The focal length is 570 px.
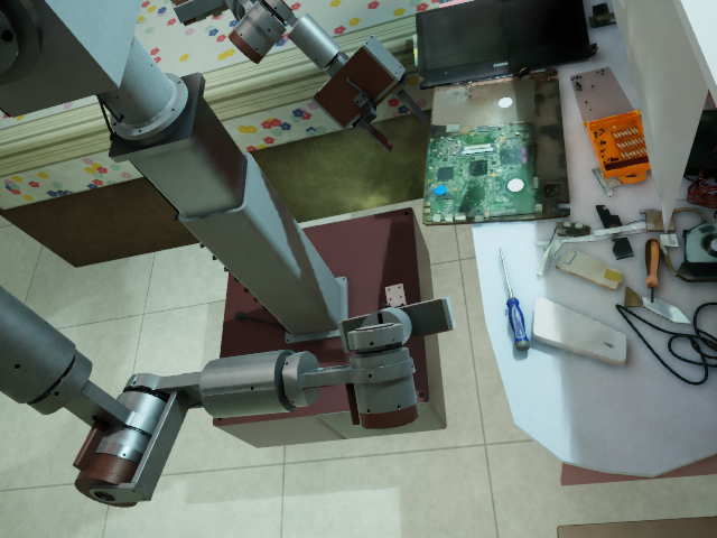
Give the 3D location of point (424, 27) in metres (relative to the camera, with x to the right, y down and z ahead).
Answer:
(0.156, -0.576, 1.361)

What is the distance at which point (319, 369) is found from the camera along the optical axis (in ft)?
2.22

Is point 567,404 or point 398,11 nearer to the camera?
point 567,404

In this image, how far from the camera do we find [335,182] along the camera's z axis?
6.433 ft

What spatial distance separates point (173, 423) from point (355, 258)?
973 millimetres

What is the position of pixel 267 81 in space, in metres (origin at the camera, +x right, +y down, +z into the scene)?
(-0.252, -0.518, 1.577)

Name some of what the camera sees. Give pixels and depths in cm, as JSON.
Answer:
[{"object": "blue screwdriver", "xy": [517, 311], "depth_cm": 93.2}, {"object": "silver metal bracket", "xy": [621, 231], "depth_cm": 96.3}, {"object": "orange bit holder tray", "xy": [635, 163], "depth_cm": 101.4}, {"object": "laptop cooling fan", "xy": [695, 253], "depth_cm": 90.4}, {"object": "black laptop screen", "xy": [545, 31], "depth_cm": 123.9}, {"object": "white tapered box", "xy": [606, 348], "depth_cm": 86.4}]

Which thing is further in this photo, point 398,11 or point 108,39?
point 398,11

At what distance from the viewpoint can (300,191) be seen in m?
2.00

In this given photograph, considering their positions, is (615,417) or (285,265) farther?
(285,265)

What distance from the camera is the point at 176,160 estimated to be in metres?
0.94

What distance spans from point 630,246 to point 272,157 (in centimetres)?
119.9

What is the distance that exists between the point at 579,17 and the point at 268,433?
1268 mm

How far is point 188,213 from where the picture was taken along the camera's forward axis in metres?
1.07

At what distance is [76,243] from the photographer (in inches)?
88.33

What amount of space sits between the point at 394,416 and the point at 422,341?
0.85m

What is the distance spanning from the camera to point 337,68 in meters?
0.97

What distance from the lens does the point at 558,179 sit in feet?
3.44
